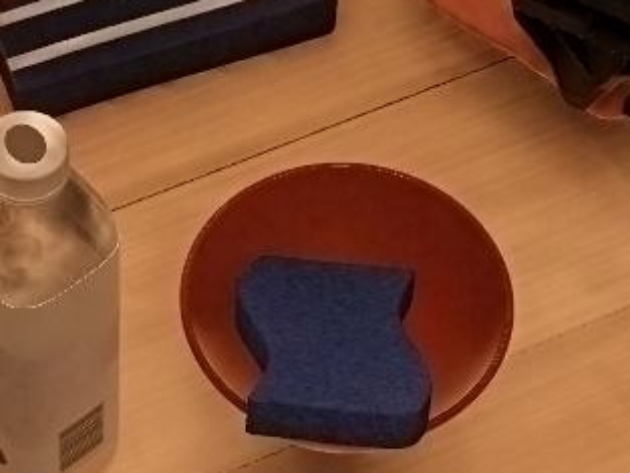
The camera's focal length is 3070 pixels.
(1) What's the range from the camera to the blue wavy block @ (315, 369)? No need to be exact.
Solution: Around 1.3 m.
(2) What's the range from the camera to the spot at (9, 61)? No need to be exact.
Solution: Around 1.4 m.
(3) What's the range from the camera to the spot at (471, 292)? No need to be exact.
Solution: Around 1.3 m.
(4) What's the range from the camera to the spot at (417, 266)? No need to be exact.
Solution: Around 1.4 m.
(5) What's the range from the camera to the spot at (319, 268)? No need to be exact.
Solution: Around 1.3 m.
(6) What's the range from the camera to the spot at (292, 248)? No need to be exact.
Solution: Around 1.4 m.
(7) Please determine how far apart the spot at (292, 248) and the blue wavy block @ (315, 369) are. No need to be exact.
Solution: Around 0.1 m.
